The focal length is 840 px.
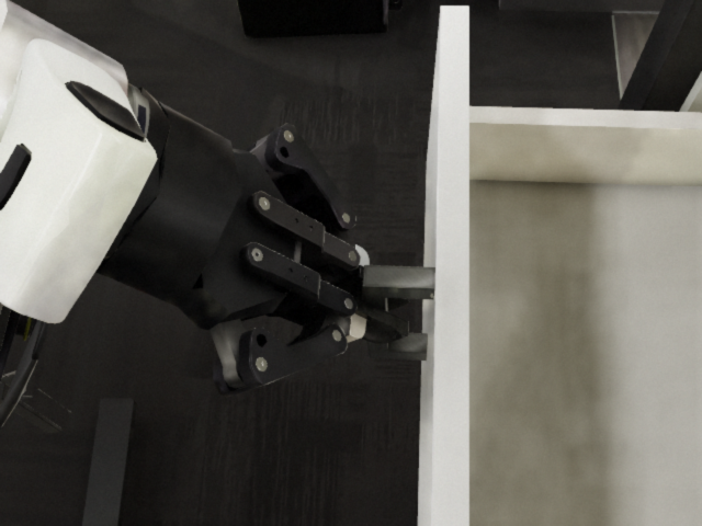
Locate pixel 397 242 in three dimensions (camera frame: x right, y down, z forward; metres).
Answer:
(0.108, -0.047, 1.953)

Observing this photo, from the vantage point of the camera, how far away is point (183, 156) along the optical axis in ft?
1.04

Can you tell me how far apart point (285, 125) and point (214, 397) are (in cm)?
149.2

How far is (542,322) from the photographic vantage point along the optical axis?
513 mm

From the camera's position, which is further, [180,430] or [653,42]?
[180,430]

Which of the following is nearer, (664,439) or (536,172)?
(664,439)

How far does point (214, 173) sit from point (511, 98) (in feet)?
6.17

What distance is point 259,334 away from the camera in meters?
0.34

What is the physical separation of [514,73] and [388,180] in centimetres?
44.6

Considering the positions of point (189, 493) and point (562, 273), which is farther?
point (189, 493)

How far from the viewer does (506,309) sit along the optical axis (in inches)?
20.37

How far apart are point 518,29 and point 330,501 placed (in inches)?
50.73

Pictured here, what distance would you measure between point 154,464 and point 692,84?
149.9 cm

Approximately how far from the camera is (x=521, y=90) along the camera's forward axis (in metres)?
2.12

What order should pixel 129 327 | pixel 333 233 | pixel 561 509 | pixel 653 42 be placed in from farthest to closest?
pixel 129 327 > pixel 653 42 > pixel 561 509 > pixel 333 233

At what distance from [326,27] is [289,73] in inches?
6.12

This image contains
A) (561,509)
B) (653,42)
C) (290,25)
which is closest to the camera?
(561,509)

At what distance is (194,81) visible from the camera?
2.15 meters

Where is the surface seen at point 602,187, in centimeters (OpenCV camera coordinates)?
(16.5, -4.9, 54.9)

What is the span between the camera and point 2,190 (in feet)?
0.83

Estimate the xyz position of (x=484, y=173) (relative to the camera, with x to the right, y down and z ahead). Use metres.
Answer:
(0.087, -0.058, 0.548)

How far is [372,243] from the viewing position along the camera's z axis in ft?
6.41

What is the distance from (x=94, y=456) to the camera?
1.69 m
